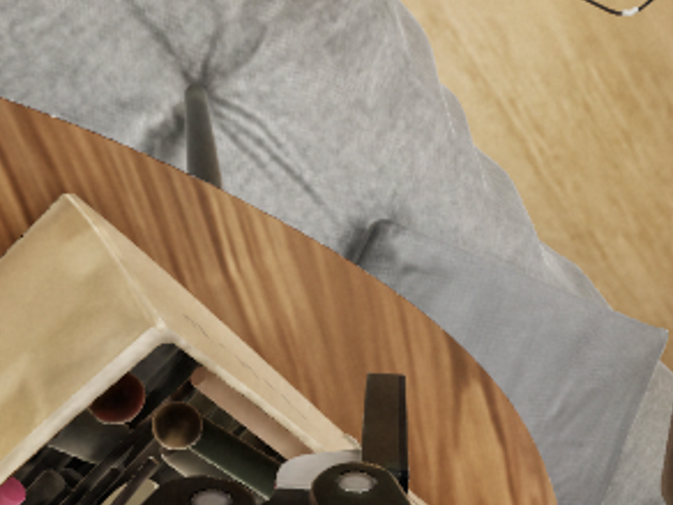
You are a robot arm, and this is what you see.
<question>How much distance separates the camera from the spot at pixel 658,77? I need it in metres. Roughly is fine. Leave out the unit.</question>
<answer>1.6</answer>
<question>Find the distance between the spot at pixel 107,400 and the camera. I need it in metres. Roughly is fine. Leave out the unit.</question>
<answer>0.2</answer>
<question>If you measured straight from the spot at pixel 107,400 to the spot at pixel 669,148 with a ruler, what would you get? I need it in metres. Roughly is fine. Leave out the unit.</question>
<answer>1.6</answer>
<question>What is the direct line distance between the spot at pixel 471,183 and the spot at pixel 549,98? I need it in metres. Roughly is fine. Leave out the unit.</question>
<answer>0.6</answer>
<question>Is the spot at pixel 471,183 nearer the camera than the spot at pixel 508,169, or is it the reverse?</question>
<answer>spot at pixel 471,183</answer>
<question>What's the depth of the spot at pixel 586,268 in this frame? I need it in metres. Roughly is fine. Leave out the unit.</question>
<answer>1.6</answer>
